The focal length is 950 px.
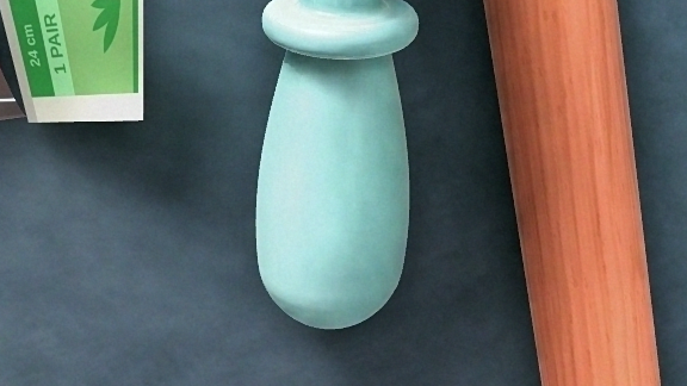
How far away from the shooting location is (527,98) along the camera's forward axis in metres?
0.188

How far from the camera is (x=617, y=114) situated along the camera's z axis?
0.620 ft

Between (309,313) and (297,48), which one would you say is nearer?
(297,48)

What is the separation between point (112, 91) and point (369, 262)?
0.062 m

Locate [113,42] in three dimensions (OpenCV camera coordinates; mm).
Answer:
(-46, -30, 188)

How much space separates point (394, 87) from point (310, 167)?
22 mm

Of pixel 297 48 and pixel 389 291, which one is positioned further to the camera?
pixel 389 291

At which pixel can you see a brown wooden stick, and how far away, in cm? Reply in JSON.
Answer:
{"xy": [575, 134], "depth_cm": 18.7}

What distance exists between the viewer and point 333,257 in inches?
7.19

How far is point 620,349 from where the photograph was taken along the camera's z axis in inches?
7.81

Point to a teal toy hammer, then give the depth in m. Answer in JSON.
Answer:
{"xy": [350, 118], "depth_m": 0.173}

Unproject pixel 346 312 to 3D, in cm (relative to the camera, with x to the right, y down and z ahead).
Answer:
(0.1, 2.4, 19.1)

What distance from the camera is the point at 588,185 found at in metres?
0.189

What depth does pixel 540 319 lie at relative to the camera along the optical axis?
205 millimetres

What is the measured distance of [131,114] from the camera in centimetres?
19.0

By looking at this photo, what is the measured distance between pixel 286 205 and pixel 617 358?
0.253 ft

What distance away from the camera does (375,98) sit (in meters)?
0.174
